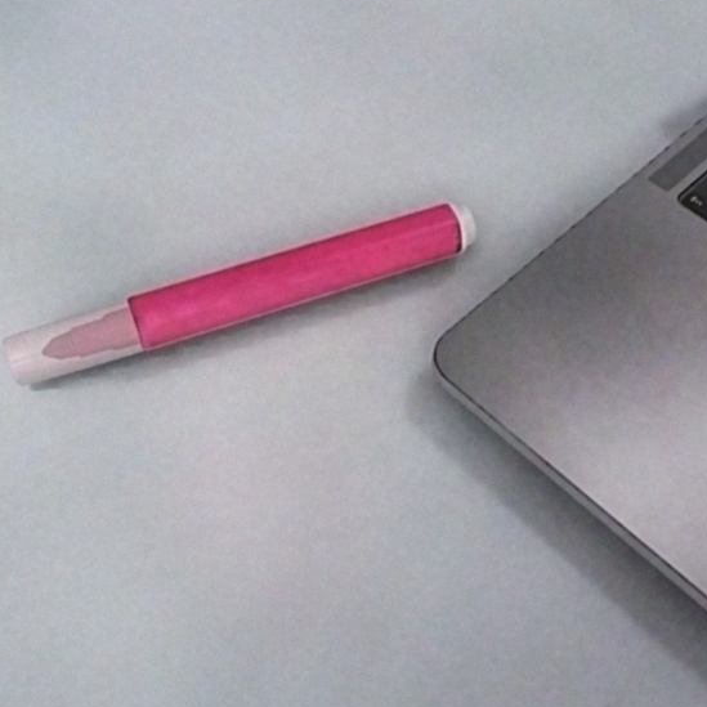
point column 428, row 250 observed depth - 23.5 cm
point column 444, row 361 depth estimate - 21.5 cm
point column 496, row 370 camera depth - 21.5 cm
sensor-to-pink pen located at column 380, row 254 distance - 23.0 cm
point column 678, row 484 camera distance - 20.0 cm
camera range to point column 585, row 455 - 20.3 cm
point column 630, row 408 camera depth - 21.1 cm
